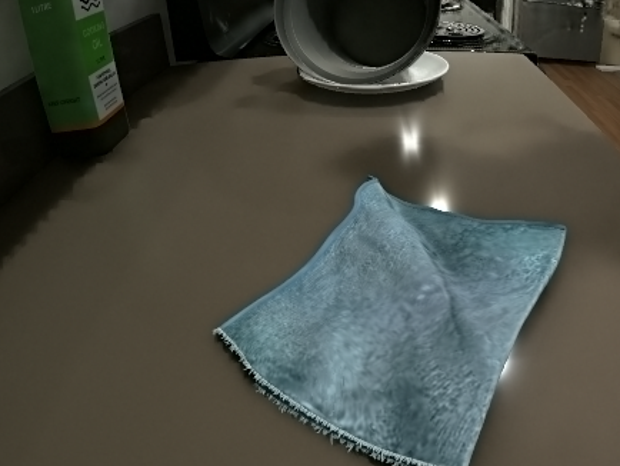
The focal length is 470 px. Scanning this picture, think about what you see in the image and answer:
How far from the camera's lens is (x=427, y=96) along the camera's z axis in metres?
0.539

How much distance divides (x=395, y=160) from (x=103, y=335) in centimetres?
27.9

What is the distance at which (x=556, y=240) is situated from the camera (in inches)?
10.48

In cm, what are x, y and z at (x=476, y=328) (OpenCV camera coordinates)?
(8.1, 4.8, 21.7)

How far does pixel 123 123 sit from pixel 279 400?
41.4 centimetres

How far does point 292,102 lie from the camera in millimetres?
558

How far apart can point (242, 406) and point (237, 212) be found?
178 millimetres

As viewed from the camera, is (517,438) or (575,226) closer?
(517,438)

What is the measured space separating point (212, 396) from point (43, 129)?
1.364 ft

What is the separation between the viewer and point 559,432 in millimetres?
181

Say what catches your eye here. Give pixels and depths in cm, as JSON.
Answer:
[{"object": "gray container", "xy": [352, 17], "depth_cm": 63.1}, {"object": "blue towel", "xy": [433, 303], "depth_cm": 24.6}]

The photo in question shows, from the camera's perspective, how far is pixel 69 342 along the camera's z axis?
26.0 cm

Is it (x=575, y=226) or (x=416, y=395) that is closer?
(x=416, y=395)

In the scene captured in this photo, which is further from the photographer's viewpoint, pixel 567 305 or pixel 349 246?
pixel 349 246

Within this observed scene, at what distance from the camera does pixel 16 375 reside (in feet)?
0.783

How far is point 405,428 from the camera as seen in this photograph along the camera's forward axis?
7.43 inches

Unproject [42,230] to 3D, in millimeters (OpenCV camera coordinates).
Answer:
(-238, 1, 370)

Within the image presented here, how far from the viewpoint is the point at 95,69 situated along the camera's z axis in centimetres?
44.2
